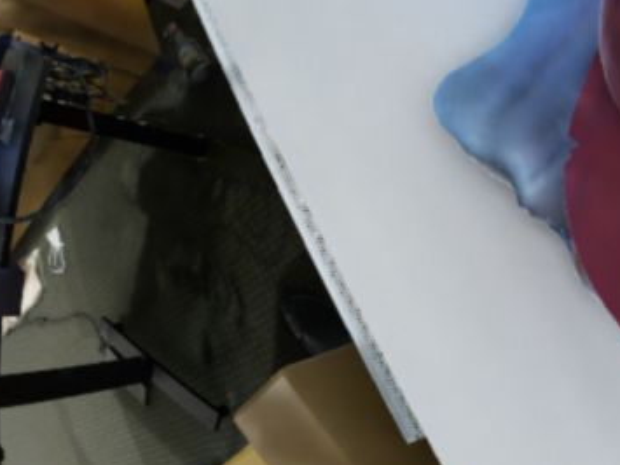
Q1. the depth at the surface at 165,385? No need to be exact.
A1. About 144cm from the camera.

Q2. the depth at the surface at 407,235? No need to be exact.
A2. About 28cm from the camera.

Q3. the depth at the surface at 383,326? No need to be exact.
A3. About 28cm from the camera.

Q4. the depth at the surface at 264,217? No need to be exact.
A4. About 133cm from the camera.

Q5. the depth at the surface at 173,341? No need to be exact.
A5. About 152cm from the camera.

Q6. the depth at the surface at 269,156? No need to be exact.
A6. About 55cm from the camera.

